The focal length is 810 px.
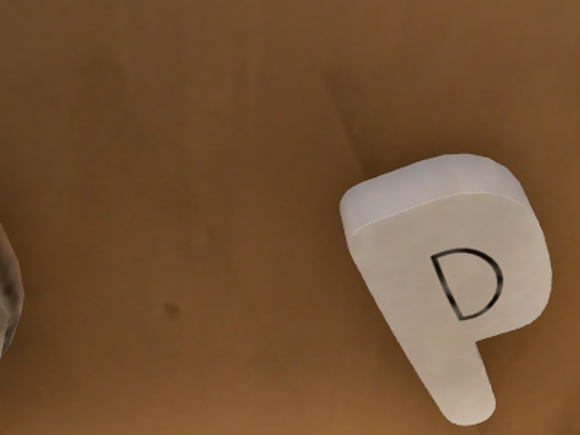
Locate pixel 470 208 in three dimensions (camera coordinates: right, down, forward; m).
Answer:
(0.027, -0.001, 0.121)

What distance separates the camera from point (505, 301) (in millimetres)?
137

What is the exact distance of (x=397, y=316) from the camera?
5.36 inches

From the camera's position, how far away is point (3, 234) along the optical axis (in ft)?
0.42

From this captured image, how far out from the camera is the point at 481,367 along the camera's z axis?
5.87 inches

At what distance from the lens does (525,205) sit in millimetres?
122

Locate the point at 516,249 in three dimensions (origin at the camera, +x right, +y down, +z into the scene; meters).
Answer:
(0.036, 0.005, 0.128)

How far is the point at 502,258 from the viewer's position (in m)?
0.13

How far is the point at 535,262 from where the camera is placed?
131 mm

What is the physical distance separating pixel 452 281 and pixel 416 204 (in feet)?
0.06

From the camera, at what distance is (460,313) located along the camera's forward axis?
13.7 cm

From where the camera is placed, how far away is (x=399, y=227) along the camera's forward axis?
122mm

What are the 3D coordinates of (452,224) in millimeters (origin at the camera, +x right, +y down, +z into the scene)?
(25, 1, 123)
